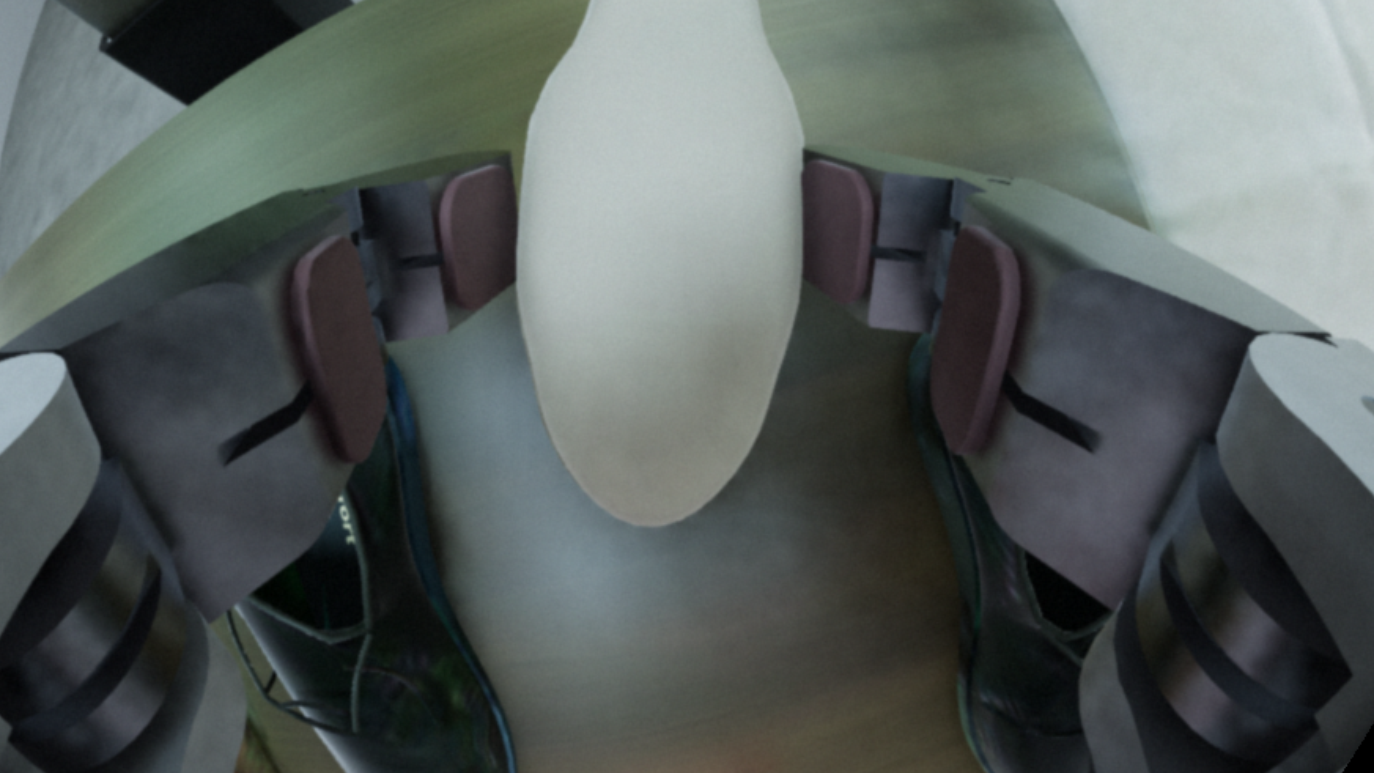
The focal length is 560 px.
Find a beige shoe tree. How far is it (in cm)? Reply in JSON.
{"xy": [677, 268], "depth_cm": 11.5}
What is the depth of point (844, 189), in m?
0.113
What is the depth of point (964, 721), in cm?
19.7
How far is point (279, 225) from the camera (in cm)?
6.4
